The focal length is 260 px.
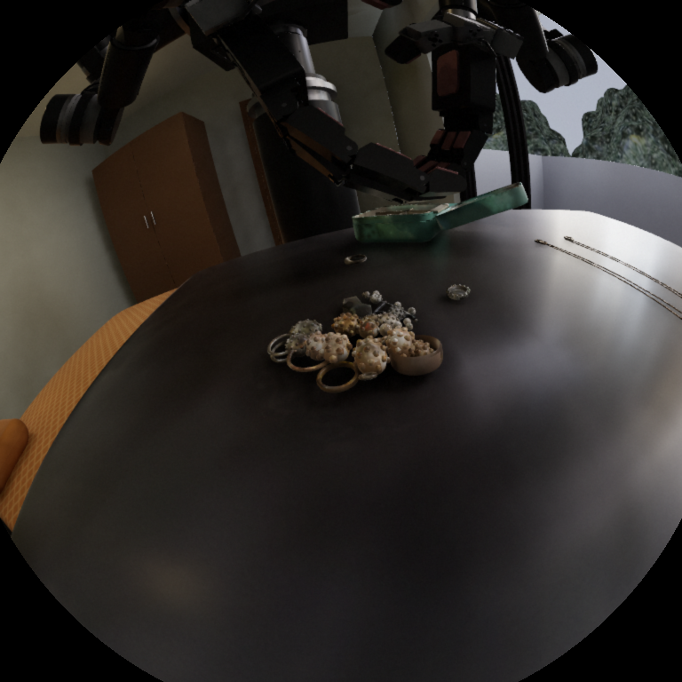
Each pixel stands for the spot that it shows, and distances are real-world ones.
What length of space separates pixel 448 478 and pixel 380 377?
0.158 ft

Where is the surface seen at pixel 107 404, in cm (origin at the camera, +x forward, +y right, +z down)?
(12.1, -15.1, 4.1)

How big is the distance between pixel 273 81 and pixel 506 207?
0.211 metres

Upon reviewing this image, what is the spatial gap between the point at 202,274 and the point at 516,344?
395mm

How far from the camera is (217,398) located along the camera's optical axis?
11.0 cm

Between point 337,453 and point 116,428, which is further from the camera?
point 116,428

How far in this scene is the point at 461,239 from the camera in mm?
245

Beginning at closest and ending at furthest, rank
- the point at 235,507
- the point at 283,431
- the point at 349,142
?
the point at 235,507
the point at 283,431
the point at 349,142

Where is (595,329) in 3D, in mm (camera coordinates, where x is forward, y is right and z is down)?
(91, 130, -6)

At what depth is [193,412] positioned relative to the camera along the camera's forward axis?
0.341ft

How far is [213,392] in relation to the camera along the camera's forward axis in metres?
0.114

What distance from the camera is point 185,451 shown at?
0.280 ft

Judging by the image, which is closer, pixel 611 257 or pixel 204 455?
pixel 204 455

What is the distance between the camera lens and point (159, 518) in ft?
0.198

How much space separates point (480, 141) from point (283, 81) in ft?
0.772

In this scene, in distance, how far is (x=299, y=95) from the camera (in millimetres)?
146

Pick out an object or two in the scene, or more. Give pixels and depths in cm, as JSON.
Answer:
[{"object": "bumpy dome ring", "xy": [296, 341], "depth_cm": 11.6}, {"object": "green jewelry case", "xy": [384, 224], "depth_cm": 25.3}, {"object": "bumpy beaded ring", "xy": [337, 346], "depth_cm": 10.2}]

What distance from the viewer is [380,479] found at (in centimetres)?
6.7
